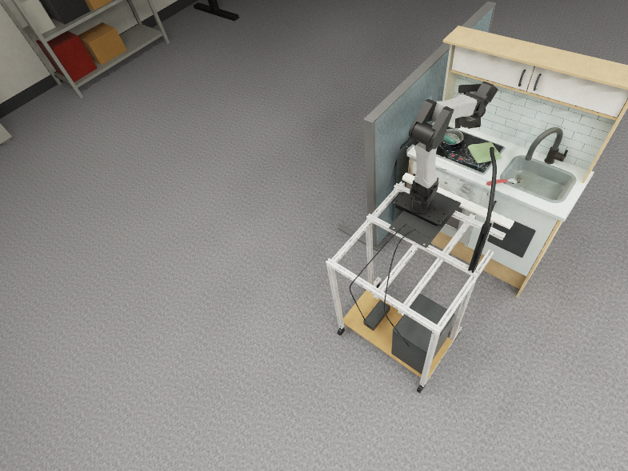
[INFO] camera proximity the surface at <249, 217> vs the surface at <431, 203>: the surface at <431, 203>
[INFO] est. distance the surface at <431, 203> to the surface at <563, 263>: 1.0 m
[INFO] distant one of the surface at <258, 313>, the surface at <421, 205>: the surface at <258, 313>
